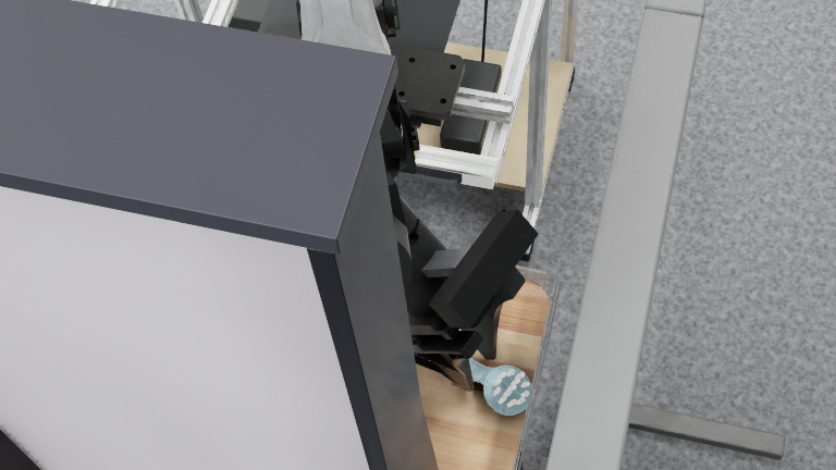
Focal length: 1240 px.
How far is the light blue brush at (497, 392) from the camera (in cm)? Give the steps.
Real size ~ 3.8 cm
Opposite edges: (494, 411), (502, 365)
Size in the image = sqrt((502 - 494)**2 + (411 - 365)**2) = 47 px
Distance = focal length * real size / size in the image = 1240 * 3.8 / 47 = 100.3 cm
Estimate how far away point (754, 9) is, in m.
1.961
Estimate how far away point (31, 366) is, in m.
0.779
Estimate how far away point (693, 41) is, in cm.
90.3
